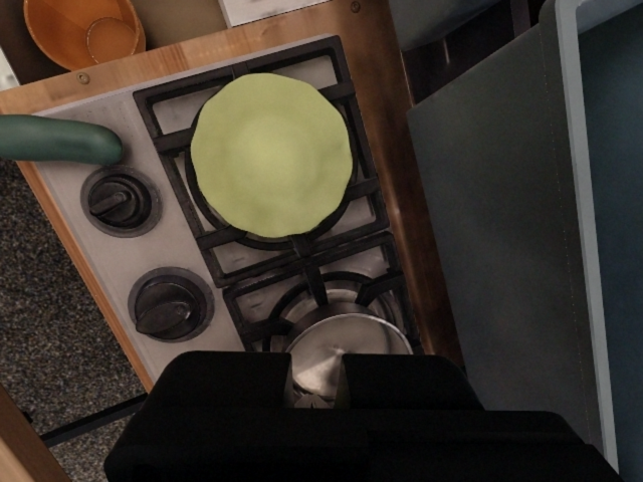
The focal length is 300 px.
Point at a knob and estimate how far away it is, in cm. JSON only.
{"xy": [122, 207], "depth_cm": 18.8}
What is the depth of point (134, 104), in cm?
19.1
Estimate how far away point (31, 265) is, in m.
0.684
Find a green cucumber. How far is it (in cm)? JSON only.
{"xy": [63, 134], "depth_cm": 16.8}
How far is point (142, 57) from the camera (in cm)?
19.4
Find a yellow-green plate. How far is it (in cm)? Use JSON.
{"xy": [243, 144], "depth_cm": 18.3}
